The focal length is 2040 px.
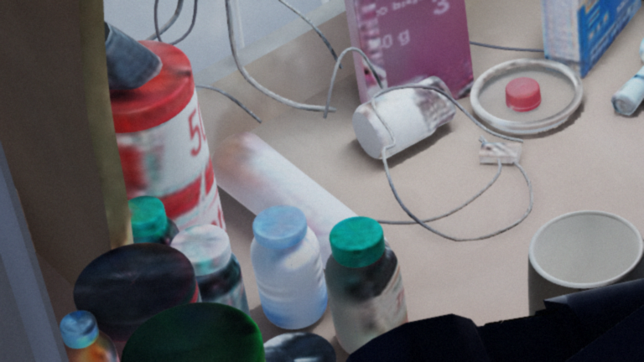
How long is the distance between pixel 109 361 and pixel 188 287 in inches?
3.28

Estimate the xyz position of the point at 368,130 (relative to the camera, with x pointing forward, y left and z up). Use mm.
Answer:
(1770, -40, 44)

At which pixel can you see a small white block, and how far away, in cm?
[506,151], 175.9 cm

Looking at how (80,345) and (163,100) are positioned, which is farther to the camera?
(163,100)

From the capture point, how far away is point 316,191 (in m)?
1.690

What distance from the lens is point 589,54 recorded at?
72.22 inches

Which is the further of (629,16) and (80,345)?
(629,16)

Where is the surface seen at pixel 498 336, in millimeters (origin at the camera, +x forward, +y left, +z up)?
(1021, -88, -78)

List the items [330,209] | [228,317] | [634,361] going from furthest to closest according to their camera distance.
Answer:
[330,209] > [228,317] > [634,361]

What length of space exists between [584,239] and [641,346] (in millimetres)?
676

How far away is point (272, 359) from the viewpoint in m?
1.562

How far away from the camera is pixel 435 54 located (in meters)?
1.804

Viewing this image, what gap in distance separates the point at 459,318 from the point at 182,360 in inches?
15.82

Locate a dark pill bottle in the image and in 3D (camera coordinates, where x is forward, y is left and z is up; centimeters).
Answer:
[356,322], at (157.1, -2.7, -10.9)

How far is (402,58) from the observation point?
179.6 centimetres

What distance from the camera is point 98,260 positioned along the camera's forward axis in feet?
5.118

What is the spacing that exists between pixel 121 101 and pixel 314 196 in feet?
0.616

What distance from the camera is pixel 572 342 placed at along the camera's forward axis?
1.032m

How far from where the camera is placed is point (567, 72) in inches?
71.99
